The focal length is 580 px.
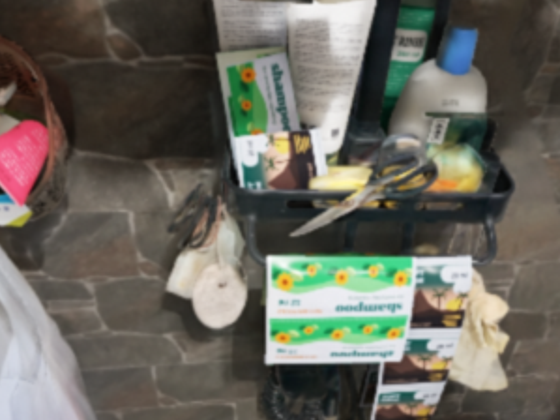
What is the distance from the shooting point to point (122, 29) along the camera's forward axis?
56.3 centimetres

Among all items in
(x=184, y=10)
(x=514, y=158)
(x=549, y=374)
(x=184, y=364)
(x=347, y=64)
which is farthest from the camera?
(x=549, y=374)

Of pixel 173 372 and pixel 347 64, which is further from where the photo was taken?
pixel 173 372

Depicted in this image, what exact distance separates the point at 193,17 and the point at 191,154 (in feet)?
0.515

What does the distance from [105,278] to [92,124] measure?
0.229 meters

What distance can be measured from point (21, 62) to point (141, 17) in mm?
114

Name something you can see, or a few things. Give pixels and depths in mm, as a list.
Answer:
- conditioner sachet strip (422,375): 610 mm
- white plastic bag (19,400): 590 mm
- green shampoo sachet strip (351,291): 532 mm
- pumice stone (210,293): 625 mm

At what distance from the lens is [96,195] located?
68.4cm

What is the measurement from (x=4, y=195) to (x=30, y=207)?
0.041m

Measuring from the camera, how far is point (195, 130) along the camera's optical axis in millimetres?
639

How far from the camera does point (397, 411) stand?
2.133 feet

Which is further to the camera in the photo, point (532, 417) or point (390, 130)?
point (532, 417)

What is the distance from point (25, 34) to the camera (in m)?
0.560

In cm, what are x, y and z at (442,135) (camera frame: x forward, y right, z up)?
(56.5, 16.3, 7.4)

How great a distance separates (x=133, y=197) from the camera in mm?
690

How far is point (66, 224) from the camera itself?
2.316ft

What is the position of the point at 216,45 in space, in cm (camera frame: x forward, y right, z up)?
(58.0, -6.2, 16.2)

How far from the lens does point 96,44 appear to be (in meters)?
0.570
